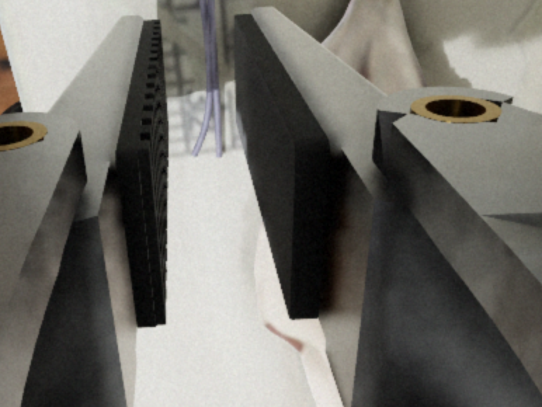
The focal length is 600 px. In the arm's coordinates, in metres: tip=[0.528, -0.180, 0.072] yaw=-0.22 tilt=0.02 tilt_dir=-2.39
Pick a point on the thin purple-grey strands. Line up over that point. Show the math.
Thin purple-grey strands: pixel (209, 18)
Going straight down, the gripper lands at: (197, 53)
Offset right in the image ≈ 0.002 m
Offset up in the image ≈ 0.008 m
Image right, in the arm's axes = (cos(yaw), sin(yaw)) = (cos(-0.22), sin(-0.22)) = (0.976, -0.218)
Image up, in the arm's axes = (-sin(yaw), cos(yaw)) = (0.218, 0.976)
Move = offset right × image right + offset up × image up = 0.002 × (0.976, -0.218) + 0.008 × (0.218, 0.976) = (0.004, 0.007) m
Goal = tip + move = (0.528, -0.180) + (0.004, 0.007) = (0.532, -0.173) m
Length of the move = √(0.004² + 0.007²) = 0.008 m
Already lined up (within 0.02 m)? 0.008 < 0.02, so yes
